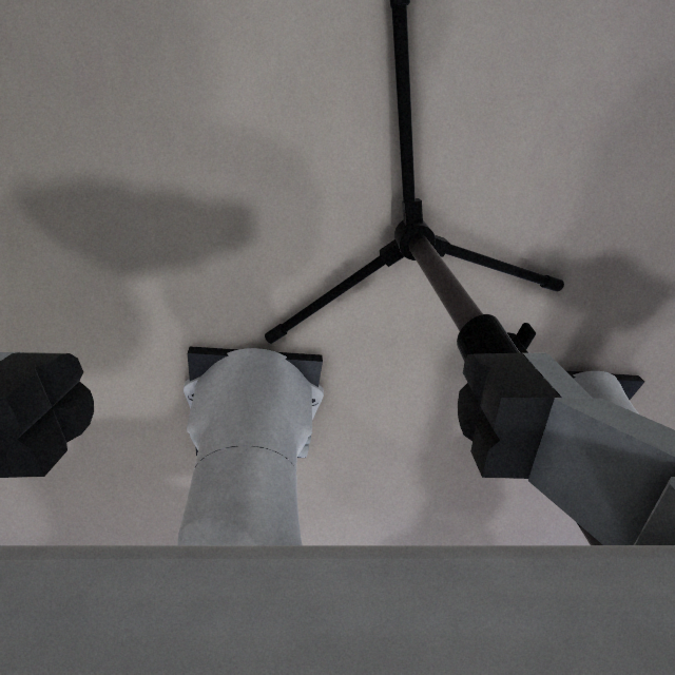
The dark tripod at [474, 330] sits 25 centimeters from the camera.
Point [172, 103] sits 33 centimeters from the camera.
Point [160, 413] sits 55 centimeters from the camera.
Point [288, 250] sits 42 centimeters from the camera.
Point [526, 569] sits 3 centimeters from the camera.
